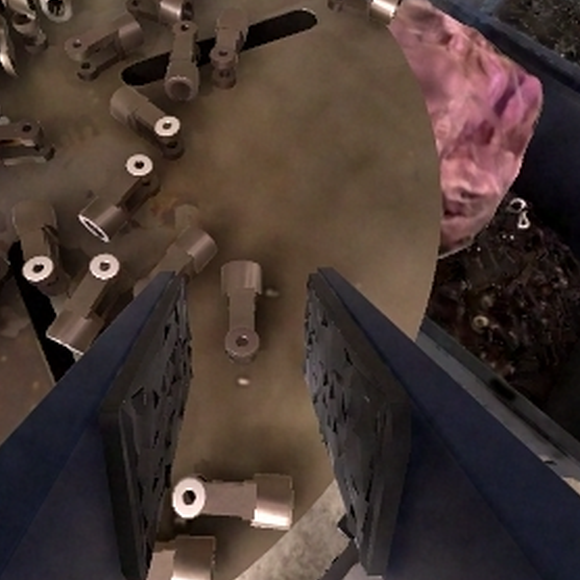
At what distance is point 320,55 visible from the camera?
190 mm

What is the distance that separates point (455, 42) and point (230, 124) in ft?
1.074

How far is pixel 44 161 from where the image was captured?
0.497 feet

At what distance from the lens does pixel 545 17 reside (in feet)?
2.177

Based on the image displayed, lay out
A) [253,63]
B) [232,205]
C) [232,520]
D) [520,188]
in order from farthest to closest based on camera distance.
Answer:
[520,188]
[253,63]
[232,205]
[232,520]

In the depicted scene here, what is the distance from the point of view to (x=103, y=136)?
16.0 centimetres

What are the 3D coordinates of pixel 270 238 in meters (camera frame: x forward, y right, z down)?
(0.149, -0.009, -0.018)

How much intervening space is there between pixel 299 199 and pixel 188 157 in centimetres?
4.8

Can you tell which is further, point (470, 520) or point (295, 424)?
point (295, 424)

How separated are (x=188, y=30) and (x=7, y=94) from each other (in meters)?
0.084

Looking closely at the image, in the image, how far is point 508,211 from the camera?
0.495m

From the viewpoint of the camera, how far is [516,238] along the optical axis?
484mm

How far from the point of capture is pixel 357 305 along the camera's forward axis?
0.215ft

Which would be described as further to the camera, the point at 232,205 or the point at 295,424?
the point at 232,205

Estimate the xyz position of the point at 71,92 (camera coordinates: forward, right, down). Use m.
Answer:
(0.167, -0.097, -0.085)

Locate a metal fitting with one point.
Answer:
[247, 284]

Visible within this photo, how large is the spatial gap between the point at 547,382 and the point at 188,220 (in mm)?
418

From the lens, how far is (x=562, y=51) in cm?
63.4
